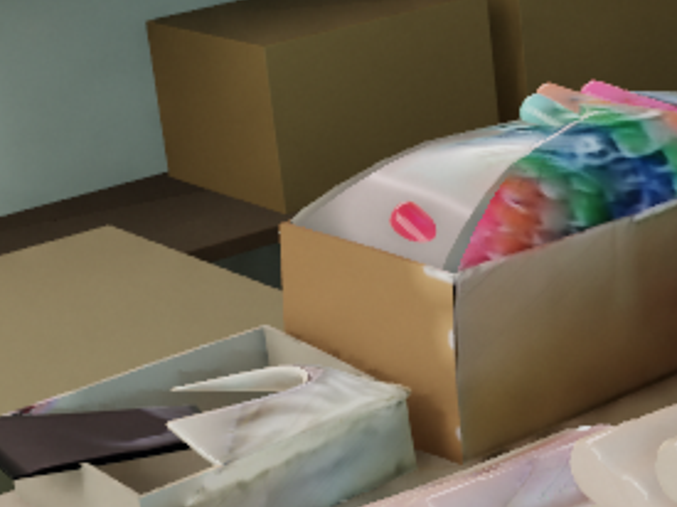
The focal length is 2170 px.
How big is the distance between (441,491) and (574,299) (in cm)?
32.6

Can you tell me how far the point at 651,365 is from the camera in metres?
1.520

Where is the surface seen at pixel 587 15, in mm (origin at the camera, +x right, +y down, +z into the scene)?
(342, -327, 2990)

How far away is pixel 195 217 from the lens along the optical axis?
282.1cm

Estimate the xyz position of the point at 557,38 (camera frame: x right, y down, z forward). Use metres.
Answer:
(0.300, -0.295, 2.968)

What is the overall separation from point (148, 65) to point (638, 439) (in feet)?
6.584

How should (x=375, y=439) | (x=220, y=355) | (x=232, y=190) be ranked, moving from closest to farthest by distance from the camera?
(x=375, y=439) < (x=220, y=355) < (x=232, y=190)

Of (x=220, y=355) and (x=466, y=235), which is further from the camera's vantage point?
(x=220, y=355)

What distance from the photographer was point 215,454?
52.87 inches

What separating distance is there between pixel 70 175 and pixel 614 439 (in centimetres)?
197.5

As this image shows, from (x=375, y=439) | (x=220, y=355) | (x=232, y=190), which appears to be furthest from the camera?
(x=232, y=190)

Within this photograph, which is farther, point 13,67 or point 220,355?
point 13,67

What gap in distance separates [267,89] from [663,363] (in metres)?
1.282

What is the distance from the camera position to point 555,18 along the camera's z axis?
116.53 inches

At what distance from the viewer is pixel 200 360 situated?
5.042ft

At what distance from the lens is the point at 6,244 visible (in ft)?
9.198

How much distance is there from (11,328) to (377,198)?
0.650 m

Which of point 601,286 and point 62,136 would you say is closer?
point 601,286

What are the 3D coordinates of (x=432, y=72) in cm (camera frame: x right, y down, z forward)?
(12.3, -23.8, 286.5)

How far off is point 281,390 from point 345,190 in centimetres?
16.6

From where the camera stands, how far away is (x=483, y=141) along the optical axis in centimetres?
152.0

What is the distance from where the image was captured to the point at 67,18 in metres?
2.953

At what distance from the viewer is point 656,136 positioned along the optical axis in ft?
4.957
